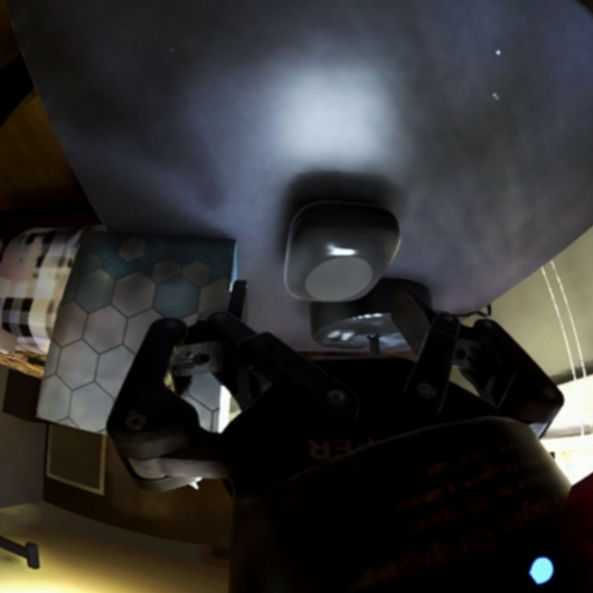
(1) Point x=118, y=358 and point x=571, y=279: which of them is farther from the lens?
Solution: point x=571, y=279
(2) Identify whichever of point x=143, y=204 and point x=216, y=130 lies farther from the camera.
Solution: point x=143, y=204
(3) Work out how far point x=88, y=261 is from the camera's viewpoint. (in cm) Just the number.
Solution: 17
